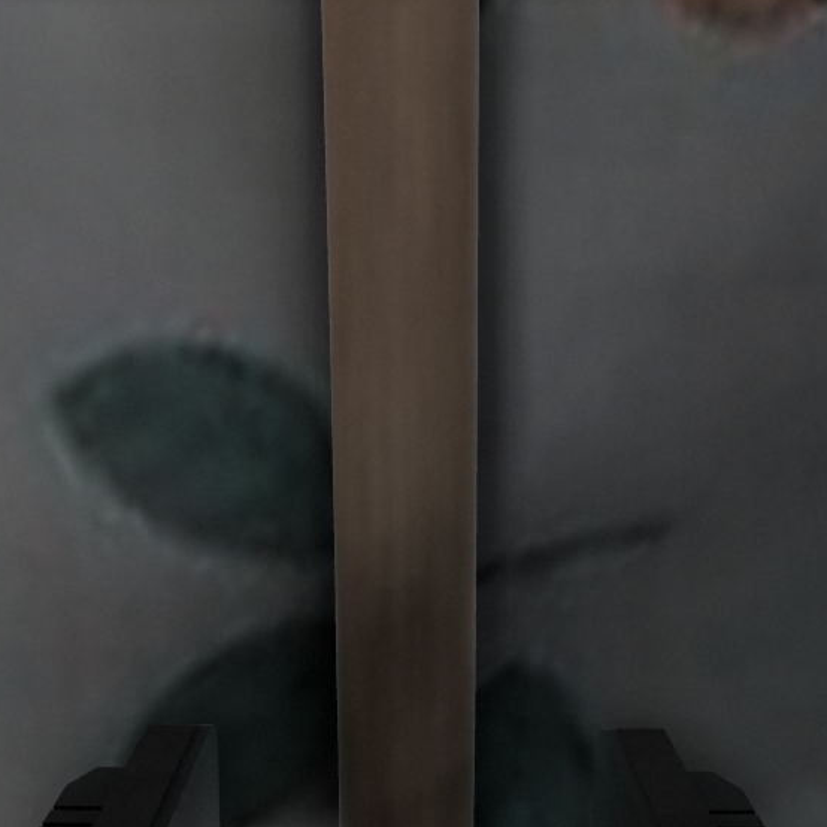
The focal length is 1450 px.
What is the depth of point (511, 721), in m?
0.170
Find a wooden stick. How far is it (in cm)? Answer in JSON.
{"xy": [406, 333], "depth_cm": 14.3}
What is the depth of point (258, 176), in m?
0.154
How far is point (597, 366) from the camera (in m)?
0.160
